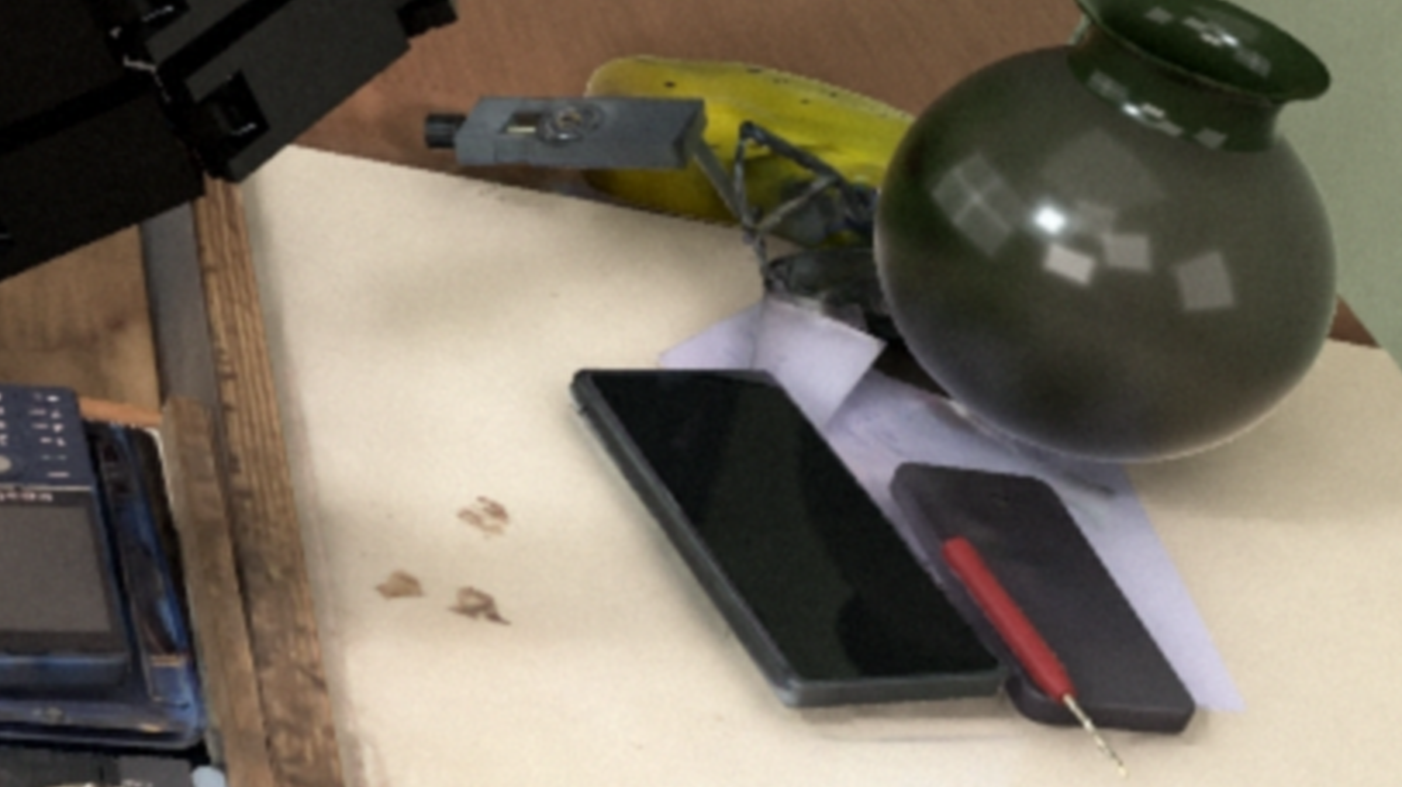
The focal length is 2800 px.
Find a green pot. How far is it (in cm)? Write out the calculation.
Location: (1068, 270)
Edges: (873, 215), (1328, 215)
Span in the image = 1328 - 873 = 455 px
True span ≈ 15.6 cm
Depth = focal length × true span / span in the image = 2800 × 15.6 / 455 = 96.0 cm
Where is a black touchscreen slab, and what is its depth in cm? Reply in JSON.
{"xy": [730, 478], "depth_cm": 89.7}
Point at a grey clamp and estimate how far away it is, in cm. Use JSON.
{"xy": [630, 119], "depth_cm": 101.5}
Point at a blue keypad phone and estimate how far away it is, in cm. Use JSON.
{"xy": [12, 567], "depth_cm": 74.1}
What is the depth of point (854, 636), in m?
0.837
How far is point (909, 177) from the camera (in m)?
0.976
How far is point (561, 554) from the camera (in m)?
0.856
